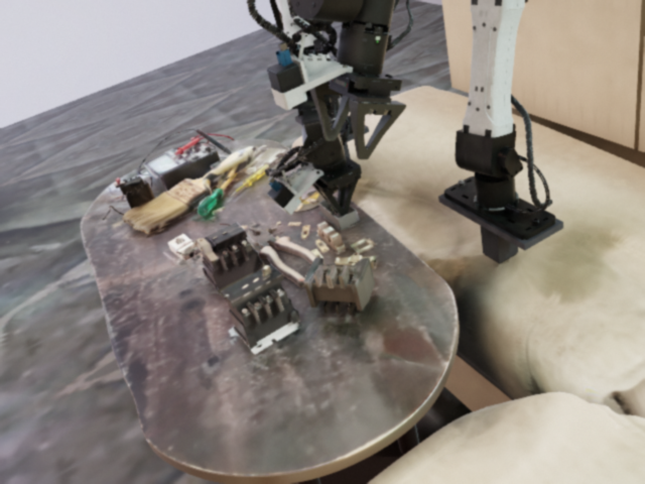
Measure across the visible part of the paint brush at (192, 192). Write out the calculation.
Physical size ~ 29.2 cm
Edges: (132, 226), (251, 160)
Size in pixels = sqrt((251 - 132)**2 + (226 - 160)**2) = 136 px
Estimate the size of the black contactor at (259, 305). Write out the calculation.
Physical size ~ 10.2 cm
Edges: (244, 278), (279, 339)
Size in pixels = sqrt((279 - 244)**2 + (339 - 278)**2) = 70 px
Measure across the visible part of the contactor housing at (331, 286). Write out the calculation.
Physical size ~ 10.1 cm
Edges: (305, 286), (373, 286)
Size in pixels = 373 - 305 = 68 px
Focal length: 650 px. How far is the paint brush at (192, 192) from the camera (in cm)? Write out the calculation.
Depth = focal length * physical size / size in pixels = 650 * 29.2 / 136 = 139.6 cm
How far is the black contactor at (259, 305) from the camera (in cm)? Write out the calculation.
Depth = focal length * physical size / size in pixels = 650 * 10.2 / 70 = 94.7 cm
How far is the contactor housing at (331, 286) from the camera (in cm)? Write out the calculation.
Depth = focal length * physical size / size in pixels = 650 * 10.1 / 68 = 96.5 cm
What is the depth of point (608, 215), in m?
1.159
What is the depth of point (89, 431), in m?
1.608
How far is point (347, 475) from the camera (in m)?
1.136
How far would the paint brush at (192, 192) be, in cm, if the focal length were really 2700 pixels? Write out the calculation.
Depth = focal length * physical size / size in pixels = 2700 * 29.2 / 136 = 579.7 cm
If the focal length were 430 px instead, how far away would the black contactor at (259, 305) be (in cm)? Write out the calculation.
Depth = focal length * physical size / size in pixels = 430 * 10.2 / 70 = 62.7 cm
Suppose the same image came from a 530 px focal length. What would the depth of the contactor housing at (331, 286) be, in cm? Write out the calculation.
Depth = focal length * physical size / size in pixels = 530 * 10.1 / 68 = 78.7 cm
